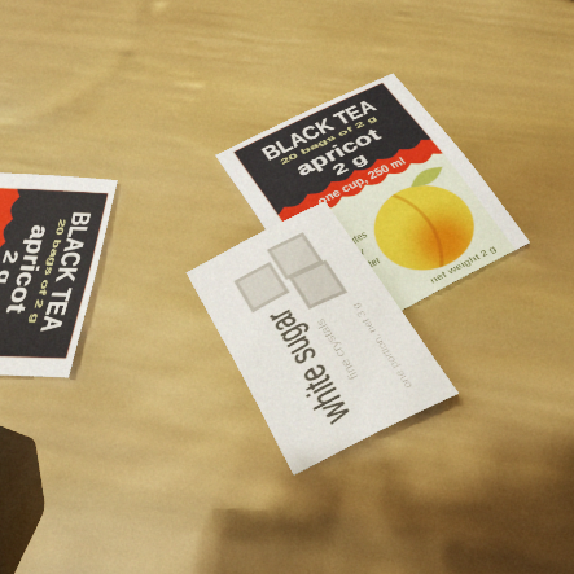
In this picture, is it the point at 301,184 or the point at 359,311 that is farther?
the point at 301,184

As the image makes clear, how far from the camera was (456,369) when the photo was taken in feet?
0.546

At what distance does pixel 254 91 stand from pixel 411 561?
0.133 meters

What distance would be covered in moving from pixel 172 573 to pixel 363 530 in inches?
1.52

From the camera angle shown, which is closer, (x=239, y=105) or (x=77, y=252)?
(x=77, y=252)

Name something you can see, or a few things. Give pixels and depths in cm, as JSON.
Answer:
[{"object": "sugar packet", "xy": [341, 376], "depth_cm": 16.1}]

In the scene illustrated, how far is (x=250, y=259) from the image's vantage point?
17.8cm

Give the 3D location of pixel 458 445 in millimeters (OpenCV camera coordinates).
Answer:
(37, 34, 158)

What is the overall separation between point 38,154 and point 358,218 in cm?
9.0

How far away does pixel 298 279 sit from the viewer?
0.173 metres

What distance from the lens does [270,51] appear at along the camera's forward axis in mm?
219

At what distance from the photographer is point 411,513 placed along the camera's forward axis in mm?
151

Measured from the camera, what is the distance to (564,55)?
214 mm

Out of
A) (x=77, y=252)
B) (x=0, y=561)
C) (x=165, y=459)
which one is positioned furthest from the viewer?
(x=77, y=252)

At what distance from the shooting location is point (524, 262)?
180 millimetres

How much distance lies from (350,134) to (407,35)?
4.5 centimetres

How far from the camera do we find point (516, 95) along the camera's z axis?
0.679ft

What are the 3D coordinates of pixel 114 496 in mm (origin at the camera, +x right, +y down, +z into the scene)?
(-36, 44, 155)
